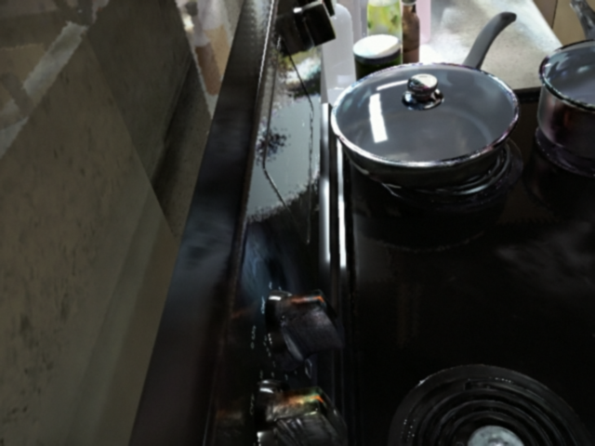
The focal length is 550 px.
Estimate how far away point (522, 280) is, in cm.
66.1
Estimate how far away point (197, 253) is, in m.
0.357
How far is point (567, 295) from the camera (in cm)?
63.6
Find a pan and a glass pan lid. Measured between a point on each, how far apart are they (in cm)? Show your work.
Pan: pixel (451, 177), depth ≈ 73.7 cm
Glass pan lid: pixel (402, 106), depth ≈ 78.8 cm
Difference in the image plane ≈ 11.9 cm
Depth difference = 78.8 - 73.7 = 5.1 cm
Total distance = √(difference in the image plane² + depth difference²) = √(11.9² + 5.1²) = 12.9 cm
